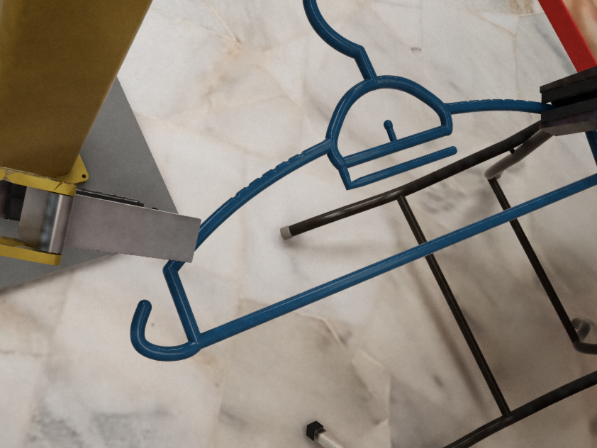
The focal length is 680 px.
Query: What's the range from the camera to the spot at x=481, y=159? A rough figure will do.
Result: 48 inches.
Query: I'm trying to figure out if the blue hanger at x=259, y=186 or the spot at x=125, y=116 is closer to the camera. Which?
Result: The blue hanger at x=259, y=186.
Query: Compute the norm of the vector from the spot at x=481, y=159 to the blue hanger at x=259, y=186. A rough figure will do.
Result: 36 inches.
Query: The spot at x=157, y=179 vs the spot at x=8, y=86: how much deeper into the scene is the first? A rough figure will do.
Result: 16 inches.
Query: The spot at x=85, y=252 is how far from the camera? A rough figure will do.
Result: 42 inches.
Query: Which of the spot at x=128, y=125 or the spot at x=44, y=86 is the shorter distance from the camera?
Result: The spot at x=44, y=86.
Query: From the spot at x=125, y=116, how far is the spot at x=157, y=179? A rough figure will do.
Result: 5 inches.
